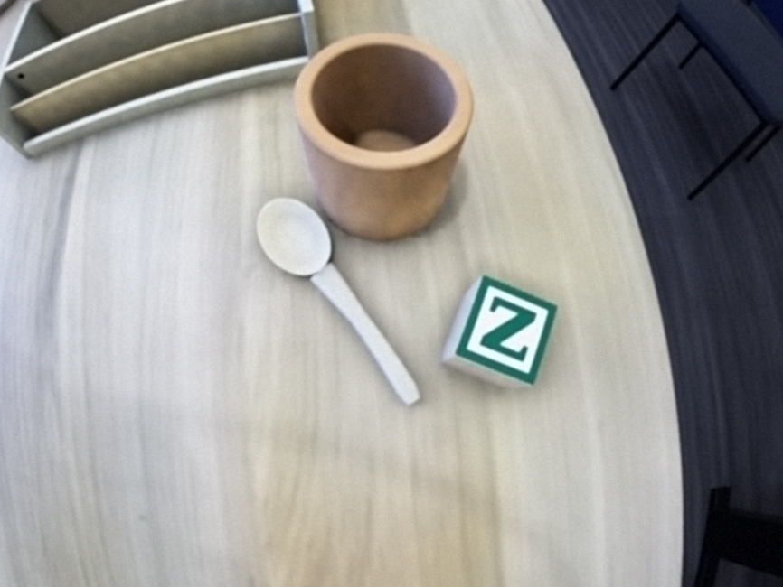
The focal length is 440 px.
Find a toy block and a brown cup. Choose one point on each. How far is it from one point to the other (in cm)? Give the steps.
Toy block: at (519, 330), depth ~ 13.3 cm
Brown cup: at (377, 131), depth ~ 18.2 cm
Gap across the image ~ 9.1 cm
Depth gap = 18.2 - 13.3 = 4.9 cm
Distance = sqrt(gap across the image**2 + depth gap**2) = sqrt(9.1**2 + 4.9**2) = 10.3 cm
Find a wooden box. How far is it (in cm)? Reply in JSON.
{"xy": [257, 15], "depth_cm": 18.9}
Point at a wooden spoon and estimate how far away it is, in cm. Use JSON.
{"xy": [296, 239], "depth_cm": 17.1}
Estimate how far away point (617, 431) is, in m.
0.148
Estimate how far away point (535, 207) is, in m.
0.176
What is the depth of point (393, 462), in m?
0.149
